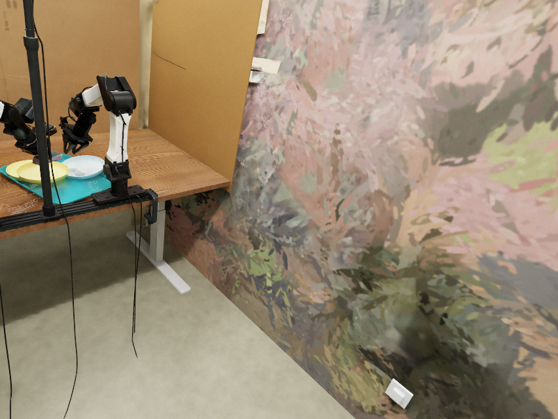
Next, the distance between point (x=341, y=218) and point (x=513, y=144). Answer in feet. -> ~2.0ft
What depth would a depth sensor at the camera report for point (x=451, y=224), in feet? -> About 3.7ft from the camera.
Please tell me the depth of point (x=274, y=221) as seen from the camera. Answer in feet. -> Depth: 5.4ft.
